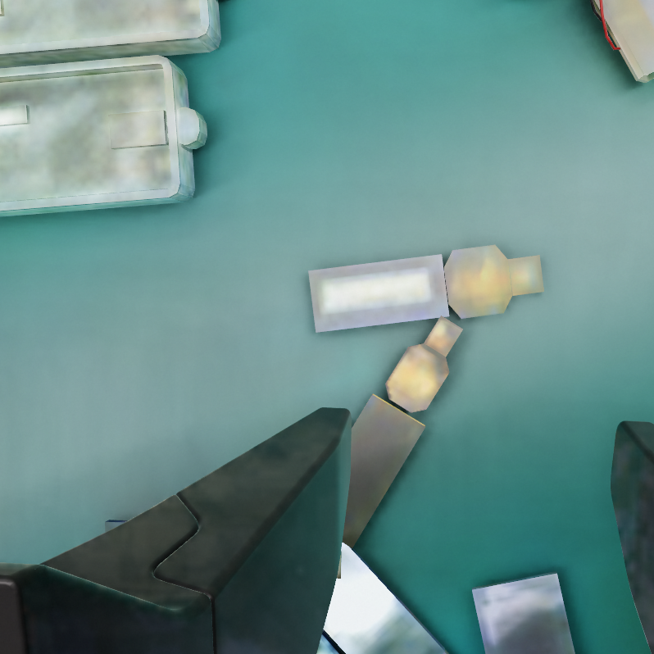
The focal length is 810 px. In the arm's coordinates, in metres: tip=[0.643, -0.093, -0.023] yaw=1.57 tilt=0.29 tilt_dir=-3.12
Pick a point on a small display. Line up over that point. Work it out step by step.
Small display: at (361, 612)
Spot straight below the gripper: (466, 399)
Gap right in the image ≈ -0.018 m
Gap up in the image ≈ -0.041 m
Image right, in the arm's axes = (cos(yaw), sin(yaw)) = (cos(1.57), sin(1.57)) = (0.001, 1.000)
Image up, in the arm's axes = (-sin(yaw), cos(yaw)) = (-1.000, 0.001)
Move = gap right × image right + gap up × image up = -0.018 × (0.001, 1.000) + (-0.041) × (-1.000, 0.001) = (0.041, -0.018) m
New position = tip + move = (0.643, -0.093) + (0.041, -0.018) = (0.684, -0.111) m
Length of the move = √(0.041² + (-0.018)²) = 0.045 m
Already lined up (within 0.02 m)? 0.045 ≥ 0.02, so no
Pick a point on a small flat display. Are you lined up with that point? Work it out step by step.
Small flat display: at (466, 282)
Spot straight below the gripper: (466, 399)
Gap right in the image ≈ -0.001 m
Gap up in the image ≈ 0.023 m
Image right, in the arm's axes = (cos(yaw), sin(yaw)) = (cos(1.57), sin(1.57)) = (0.001, 1.000)
Image up, in the arm's axes = (-sin(yaw), cos(yaw)) = (-1.000, 0.001)
Move = gap right × image right + gap up × image up = -0.001 × (0.001, 1.000) + 0.023 × (-1.000, 0.001) = (-0.023, -0.001) m
New position = tip + move = (0.643, -0.093) + (-0.023, -0.001) = (0.620, -0.094) m
Length of the move = √((-0.023)² + (-0.001)²) = 0.023 m
Lined up (within 0.02 m)? 0.023 ≥ 0.02, so no
